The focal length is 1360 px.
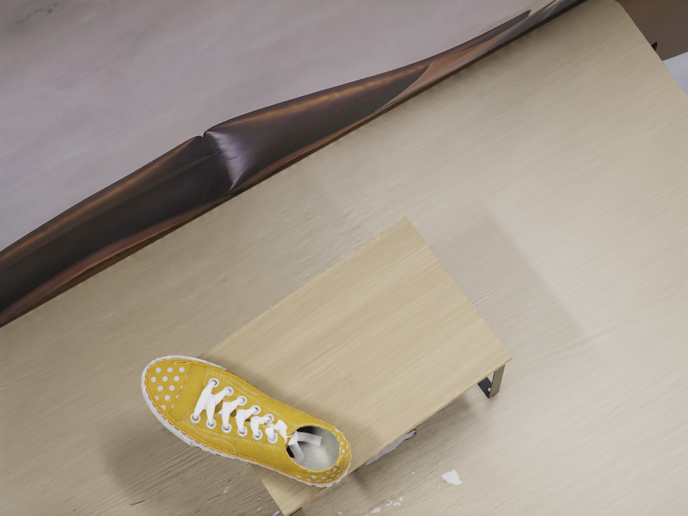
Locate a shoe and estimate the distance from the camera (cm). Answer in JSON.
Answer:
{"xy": [168, 383], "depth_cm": 143.2}

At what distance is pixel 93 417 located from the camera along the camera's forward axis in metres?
1.643

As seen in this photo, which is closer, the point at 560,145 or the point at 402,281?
the point at 402,281

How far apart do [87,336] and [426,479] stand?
44.9cm

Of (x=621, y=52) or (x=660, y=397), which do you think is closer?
(x=660, y=397)

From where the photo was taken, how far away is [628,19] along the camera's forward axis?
1.768 meters

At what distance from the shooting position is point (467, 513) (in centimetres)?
158.8

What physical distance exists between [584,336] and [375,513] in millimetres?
329

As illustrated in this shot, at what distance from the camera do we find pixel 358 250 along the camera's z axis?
1519 mm

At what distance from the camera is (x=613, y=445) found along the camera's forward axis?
1.604m

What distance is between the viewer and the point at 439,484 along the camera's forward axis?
1600mm

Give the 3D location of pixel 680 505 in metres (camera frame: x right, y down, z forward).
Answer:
(0.389, 0.287, 1.580)

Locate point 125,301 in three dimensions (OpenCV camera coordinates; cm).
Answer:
(-26.9, 5.4, 168.5)

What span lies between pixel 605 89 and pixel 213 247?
21.13 inches

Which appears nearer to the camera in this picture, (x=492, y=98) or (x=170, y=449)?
(x=170, y=449)

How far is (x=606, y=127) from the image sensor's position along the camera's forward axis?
5.658ft

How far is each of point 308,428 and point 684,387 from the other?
47.8 centimetres

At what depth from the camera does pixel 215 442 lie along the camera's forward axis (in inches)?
56.10
